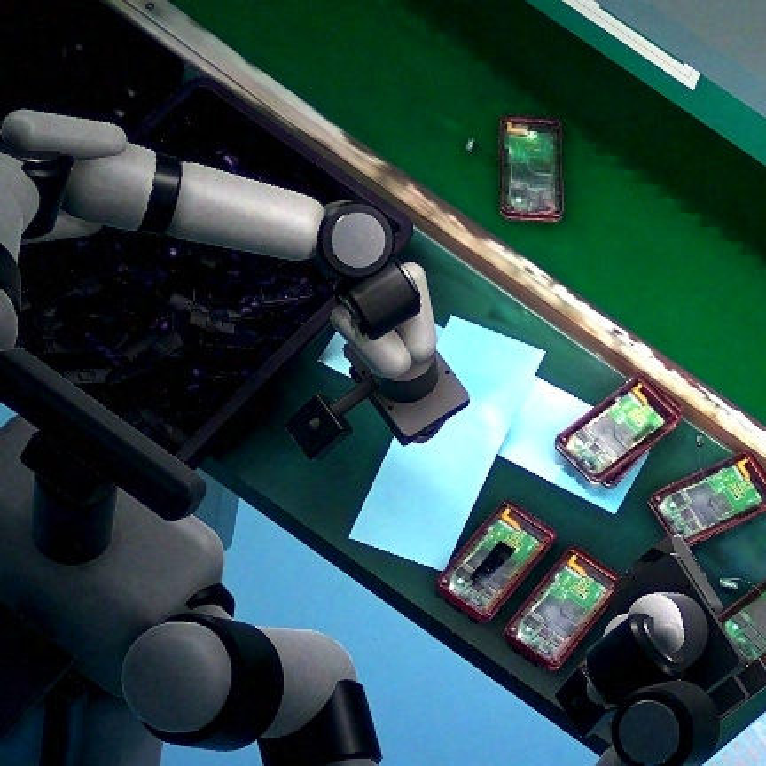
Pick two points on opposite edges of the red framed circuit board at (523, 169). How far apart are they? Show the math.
Physical span ≈ 5.9 cm
Edge pixels: (500, 169), (563, 169)
Apparent span = 563 - 500 = 63 px
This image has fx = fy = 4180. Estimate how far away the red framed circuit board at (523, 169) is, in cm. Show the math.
Distance = focal length * physical span / apparent span = 4180 * 5.9 / 63 = 391.5 cm
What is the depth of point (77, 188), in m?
3.294
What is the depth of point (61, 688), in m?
3.094
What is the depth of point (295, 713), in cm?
308.5
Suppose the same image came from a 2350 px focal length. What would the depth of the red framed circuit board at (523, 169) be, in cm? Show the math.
Distance = focal length * physical span / apparent span = 2350 * 5.9 / 63 = 220.1 cm
